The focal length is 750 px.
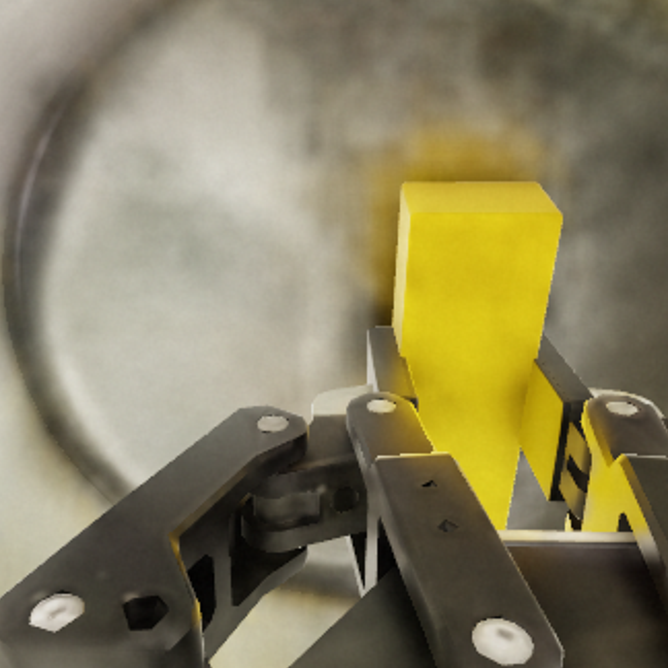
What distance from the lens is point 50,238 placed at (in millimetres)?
158

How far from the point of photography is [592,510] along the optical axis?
119mm

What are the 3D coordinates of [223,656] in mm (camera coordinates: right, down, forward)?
(-28, 82, 189)

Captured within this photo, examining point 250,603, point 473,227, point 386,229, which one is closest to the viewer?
point 250,603

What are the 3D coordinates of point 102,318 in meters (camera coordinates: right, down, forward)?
(-0.053, -0.004, 0.169)

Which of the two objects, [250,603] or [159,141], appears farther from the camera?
[159,141]

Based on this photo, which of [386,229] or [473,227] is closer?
[473,227]

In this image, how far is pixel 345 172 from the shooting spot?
6.04 inches

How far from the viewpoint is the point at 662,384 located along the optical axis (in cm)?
18.2

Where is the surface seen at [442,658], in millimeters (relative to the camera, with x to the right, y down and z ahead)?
(10, 31, 73)

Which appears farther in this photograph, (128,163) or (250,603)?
(128,163)

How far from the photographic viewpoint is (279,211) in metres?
0.157

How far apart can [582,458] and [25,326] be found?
0.121 meters

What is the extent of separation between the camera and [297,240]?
161 millimetres

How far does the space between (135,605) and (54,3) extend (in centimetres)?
8.1

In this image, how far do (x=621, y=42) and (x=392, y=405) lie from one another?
0.081 meters

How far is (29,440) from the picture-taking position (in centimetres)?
17.4

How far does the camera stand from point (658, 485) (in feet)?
0.323

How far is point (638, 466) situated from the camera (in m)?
0.103

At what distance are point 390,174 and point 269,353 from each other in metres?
0.051

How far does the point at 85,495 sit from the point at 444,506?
12.2 cm

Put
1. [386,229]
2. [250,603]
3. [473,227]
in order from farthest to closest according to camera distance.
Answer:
[386,229], [473,227], [250,603]

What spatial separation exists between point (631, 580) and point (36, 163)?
5.06 inches
